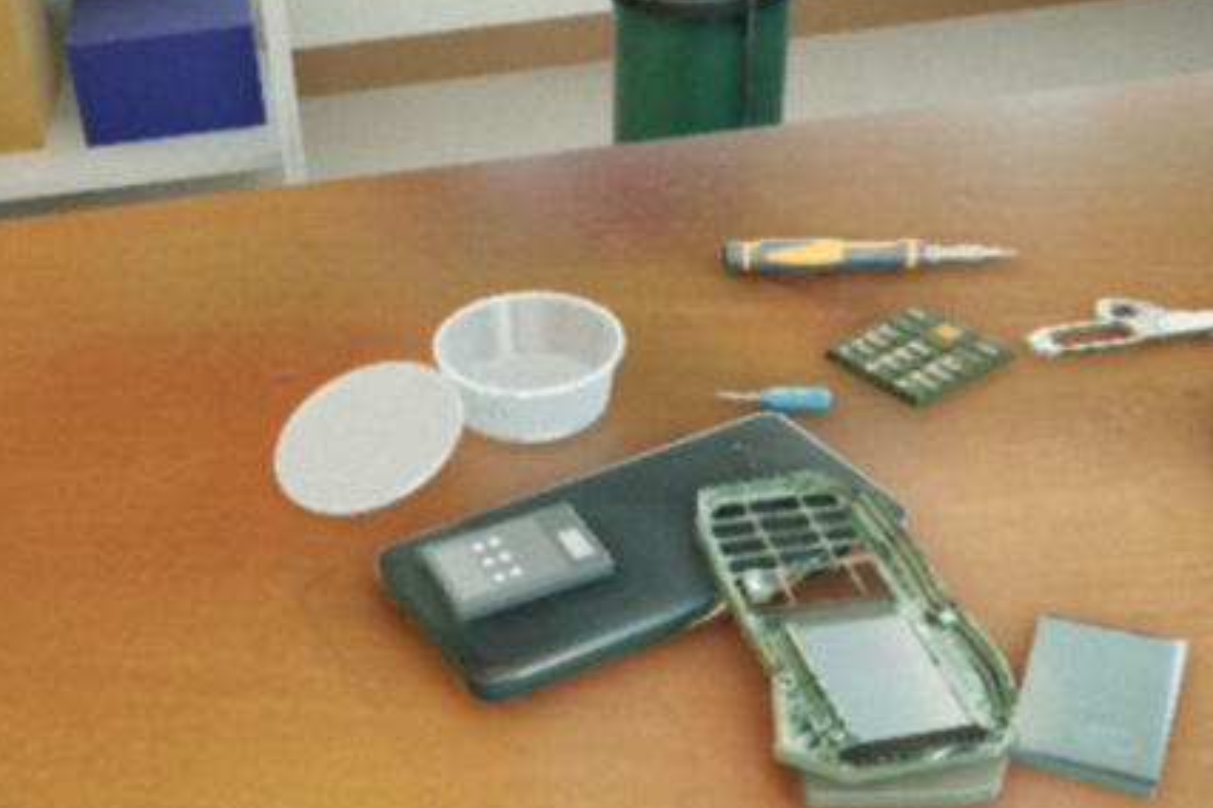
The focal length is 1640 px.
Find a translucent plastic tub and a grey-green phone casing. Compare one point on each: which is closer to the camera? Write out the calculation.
Translucent plastic tub: at (539, 399), depth ≈ 58.9 cm
Grey-green phone casing: at (963, 775), depth ≈ 45.5 cm
Comparison: 45.5 < 58.9
Closer to the camera: grey-green phone casing
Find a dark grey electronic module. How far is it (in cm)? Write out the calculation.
Location: (482, 567)
Edges: (435, 586), (592, 536)
Size in pixels = sqrt((592 - 435)^2 + (586 - 536)^2) = 165 px
Physical size ≈ 5.4 cm
Depth = focal length * physical size / size in pixels = 1640 * 5.4 / 165 = 53.7 cm
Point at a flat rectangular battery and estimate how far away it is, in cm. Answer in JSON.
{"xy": [1106, 678], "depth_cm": 48.3}
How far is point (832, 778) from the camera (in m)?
0.458
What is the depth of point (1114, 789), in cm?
45.6
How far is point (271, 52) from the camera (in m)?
2.197
